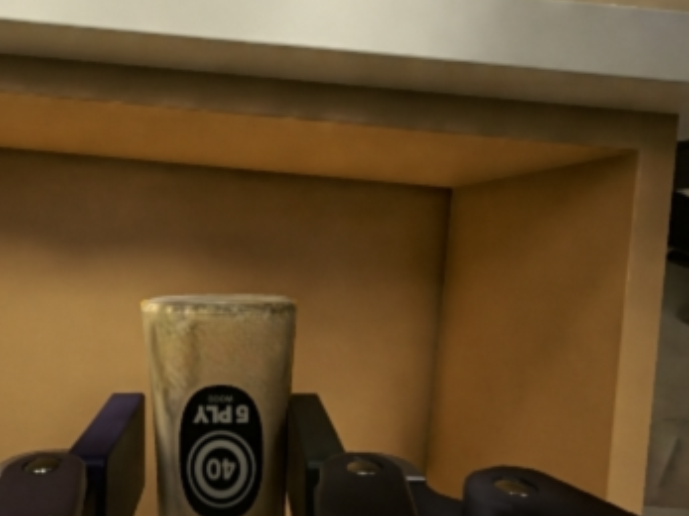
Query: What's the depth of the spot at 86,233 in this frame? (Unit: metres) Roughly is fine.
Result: The depth at the spot at 86,233 is 0.29 m.
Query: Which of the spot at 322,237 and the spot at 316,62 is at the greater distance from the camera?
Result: Of the pair the spot at 322,237 and the spot at 316,62, the one farther out is the spot at 322,237.
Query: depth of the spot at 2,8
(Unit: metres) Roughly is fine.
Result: The estimated depth of the spot at 2,8 from the camera is 0.12 m.
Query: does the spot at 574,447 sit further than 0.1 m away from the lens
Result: yes
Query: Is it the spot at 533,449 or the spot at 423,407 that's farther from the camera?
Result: Of the spot at 533,449 and the spot at 423,407, the one with the larger depth is the spot at 423,407.
